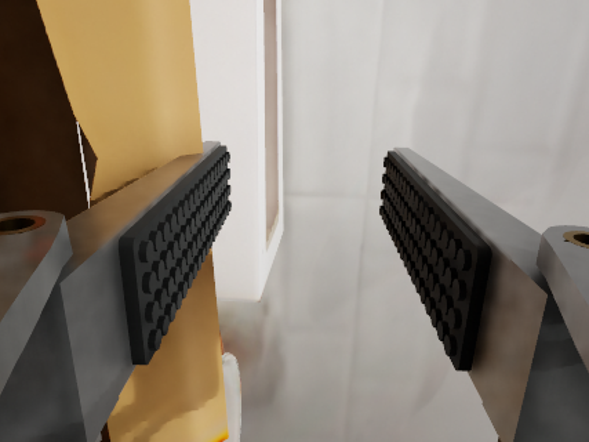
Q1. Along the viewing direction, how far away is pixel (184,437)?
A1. It's roughly 12.9 centimetres from the lens.

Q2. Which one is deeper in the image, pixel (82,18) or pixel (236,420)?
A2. Pixel (236,420) is deeper.

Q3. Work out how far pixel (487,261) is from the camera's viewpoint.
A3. Somewhere near 5.9 centimetres.

